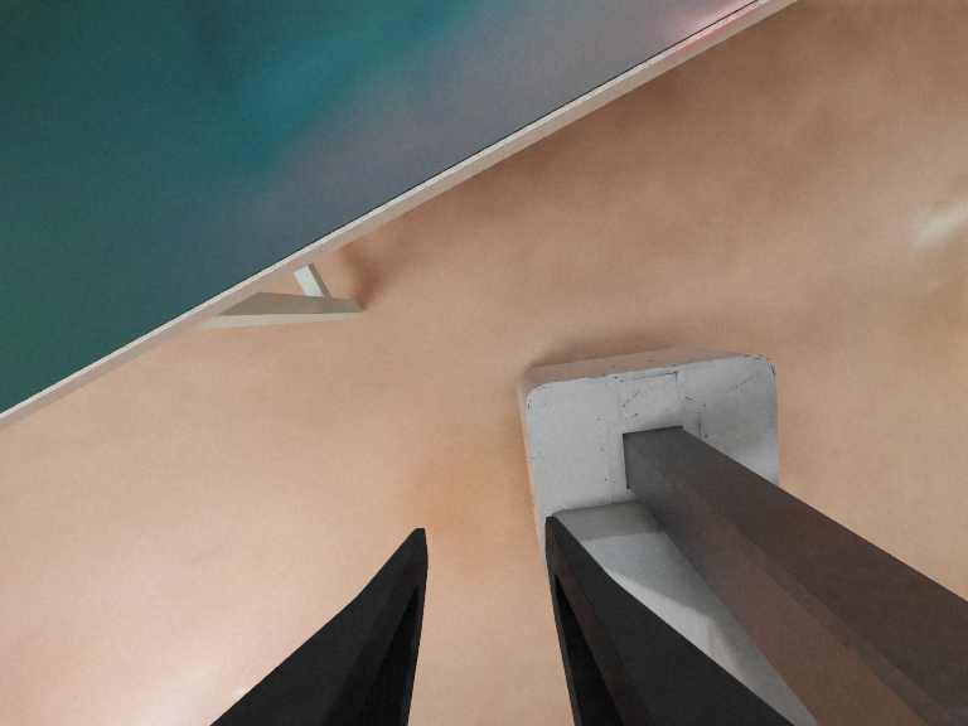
Shift the hand to face the spot at pixel x=459, y=90: how much over and up or down?
A. 1.2 cm to the left, 15.7 cm up
B. 1.2 cm to the left, 15.7 cm down

A.

if the hand moves 5 cm straight ahead, does it still fall short of the spot at pixel x=459, y=90
A. Yes
B. No

A.

How far away does the spot at pixel x=17, y=329 sit from the point where this was shot?
A. 13.0 cm
B. 18.3 cm

B.

wrist camera vertical offset from the gripper's centerline to the spot at pixel x=17, y=329
A. 4.3 cm up
B. 4.3 cm down

A.

How much space is there between your fingertips and the spot at pixel x=840, y=606?
A. 37.7 cm
B. 73.2 cm
C. 10.0 cm
D. 19.4 cm

A.

Estimate how far the spot at pixel x=17, y=329 sits to the left or right of the gripper tips.
A. 25.1 cm to the left
B. 25.1 cm to the right

A.

